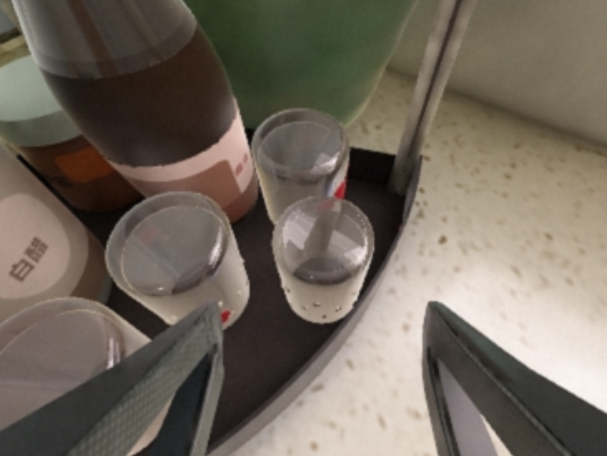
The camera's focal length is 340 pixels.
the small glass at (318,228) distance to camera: 154 millimeters
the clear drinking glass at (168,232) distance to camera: 150 millimeters
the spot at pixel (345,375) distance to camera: 190 millimeters
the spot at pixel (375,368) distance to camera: 191 millimeters
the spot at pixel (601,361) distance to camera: 186 millimeters
